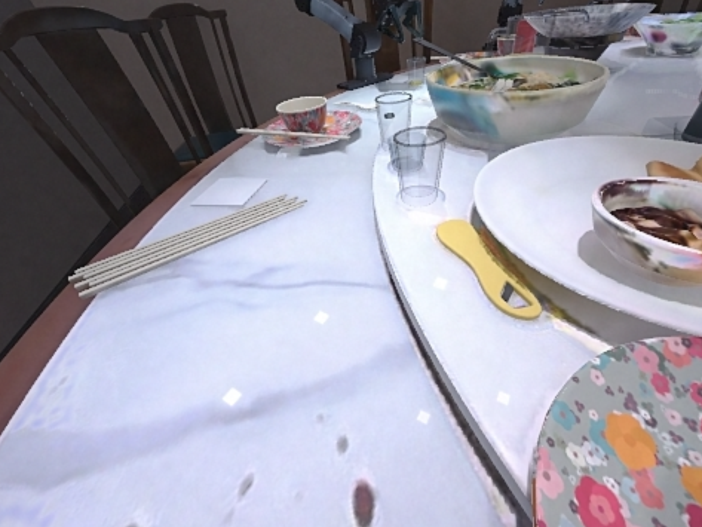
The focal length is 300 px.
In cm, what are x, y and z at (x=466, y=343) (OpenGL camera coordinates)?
(8.2, -5.5, -20.2)

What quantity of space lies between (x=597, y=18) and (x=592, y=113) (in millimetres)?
286

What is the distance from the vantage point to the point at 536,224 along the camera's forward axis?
0.266m

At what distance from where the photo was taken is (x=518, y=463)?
0.149 metres

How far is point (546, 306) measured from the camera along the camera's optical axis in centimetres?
21.3

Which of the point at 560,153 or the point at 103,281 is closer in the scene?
the point at 560,153

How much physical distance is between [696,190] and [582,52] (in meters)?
0.684

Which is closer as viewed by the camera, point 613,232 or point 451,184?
point 613,232

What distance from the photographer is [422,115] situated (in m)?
0.577

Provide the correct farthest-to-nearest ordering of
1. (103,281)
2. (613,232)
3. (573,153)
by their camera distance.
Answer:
(103,281)
(573,153)
(613,232)

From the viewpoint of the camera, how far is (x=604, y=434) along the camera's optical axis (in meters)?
0.136

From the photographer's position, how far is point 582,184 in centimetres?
31.1

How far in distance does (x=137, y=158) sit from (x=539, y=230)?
1142mm

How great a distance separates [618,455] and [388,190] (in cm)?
31.1

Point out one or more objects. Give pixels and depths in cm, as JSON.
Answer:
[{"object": "small white sauce bowl", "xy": [635, 218], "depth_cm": 21.2}, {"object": "wooden chair", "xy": [91, 83], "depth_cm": 87.4}, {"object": "clear glass", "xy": [416, 167], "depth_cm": 29.8}, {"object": "noodle bowl", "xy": [567, 94], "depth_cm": 34.4}]

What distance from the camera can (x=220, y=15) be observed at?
56.64 inches

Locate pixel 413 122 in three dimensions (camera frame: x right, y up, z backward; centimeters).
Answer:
(12.5, 26.7, -55.1)

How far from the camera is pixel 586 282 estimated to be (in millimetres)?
187
